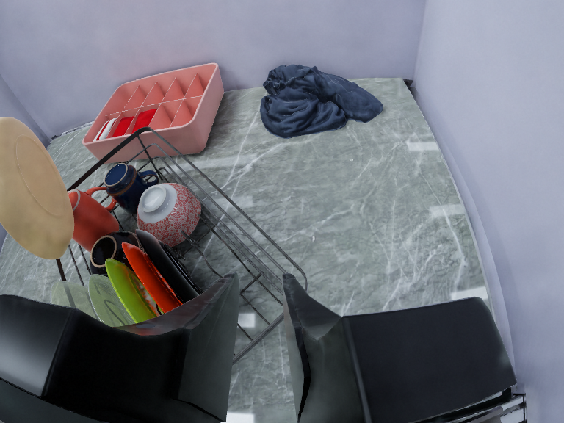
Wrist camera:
Question: How far are the surface at <532, 367> and the dark blue mug at <131, 182> from each other?
[A] 0.694 metres
[B] 1.298 metres
Answer: A

Question: Figure out whether the dark blue mug at <131, 182> or the surface at <236, 46> is nearer the camera.
[A] the surface at <236, 46>
[B] the dark blue mug at <131, 182>
Answer: B

Question: What's the camera's distance to the dark blue cloth at <306, 100>?
[A] 0.266 metres
[B] 0.537 metres
[C] 1.084 metres
Answer: B

Question: Estimate the camera's range to the black wire dish rack at <84, 177>.
[A] 0.410 metres
[B] 0.197 metres
Answer: A

Question: Range to the surface at <532, 367>?
[A] 0.853 metres
[B] 0.252 metres
[C] 0.463 metres
Answer: B

Question: is the surface at <135, 161> nearer to camera compared to the surface at <70, 262>
[A] No
[B] Yes
Answer: A

Question: Say the depth of the surface at <423, 268>.
[A] 0.598 metres
[B] 0.370 metres
[C] 0.966 metres
Answer: B

Question: Say the depth of the surface at <197, 292>.
[A] 0.634 metres
[B] 0.302 metres
[C] 0.438 metres
Answer: B

